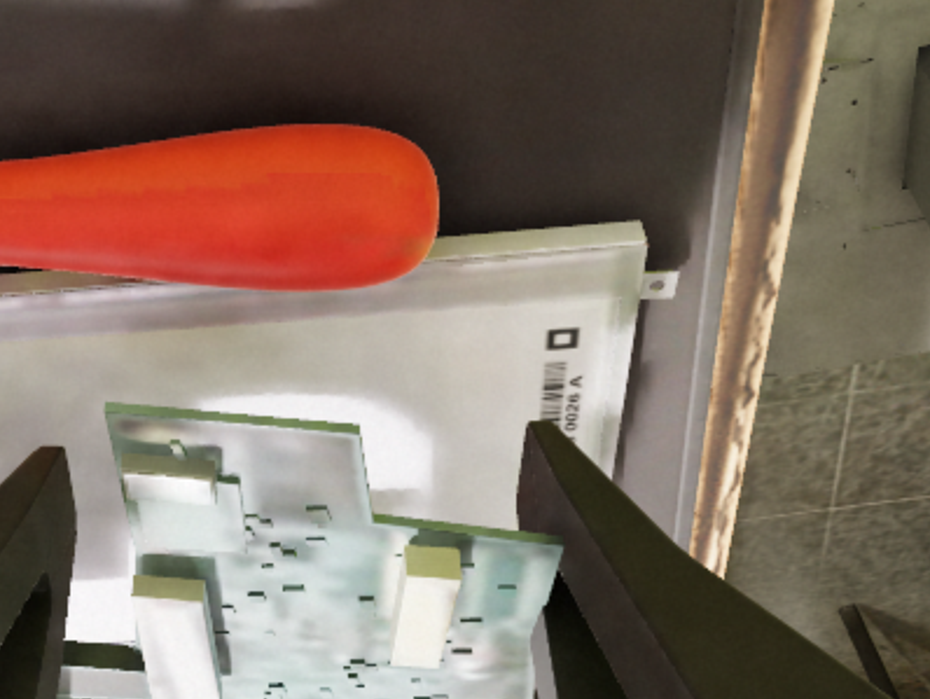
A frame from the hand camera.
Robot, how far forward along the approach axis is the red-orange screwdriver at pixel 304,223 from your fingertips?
roughly 1.9 centimetres

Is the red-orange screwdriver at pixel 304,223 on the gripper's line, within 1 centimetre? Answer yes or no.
no

